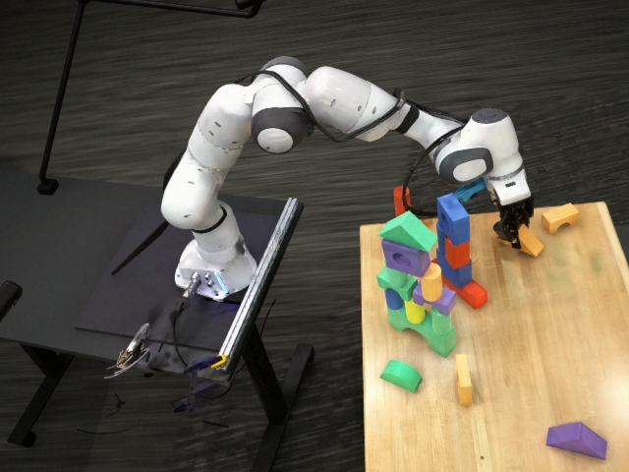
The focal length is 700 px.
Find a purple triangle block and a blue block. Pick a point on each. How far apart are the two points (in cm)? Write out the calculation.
Purple triangle block: at (583, 439), depth ~ 126.0 cm
Blue block: at (453, 221), depth ~ 137.4 cm
Difference across the image ~ 44.8 cm
Depth difference = 137.4 - 126.0 = 11.4 cm
Distance = sqrt(difference across the image**2 + depth difference**2) = sqrt(44.8**2 + 11.4**2) = 46.2 cm
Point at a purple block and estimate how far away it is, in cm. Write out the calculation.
Position in the image: (404, 264)
Edges: (383, 251), (429, 266)
Apparent span = sqrt((429 - 383)**2 + (266 - 251)**2) = 48 px
True span ~ 9.1 cm
Depth = focal length * true span / apparent span = 700 * 9.1 / 48 = 132.7 cm
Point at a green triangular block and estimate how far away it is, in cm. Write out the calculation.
Position in the image: (398, 226)
Edges: (388, 221), (438, 238)
Apparent span = sqrt((438 - 388)**2 + (238 - 221)**2) = 53 px
True span ~ 9.7 cm
Depth = focal length * true span / apparent span = 700 * 9.7 / 53 = 128.1 cm
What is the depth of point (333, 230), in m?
3.121
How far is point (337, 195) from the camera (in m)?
3.272
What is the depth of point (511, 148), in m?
1.440
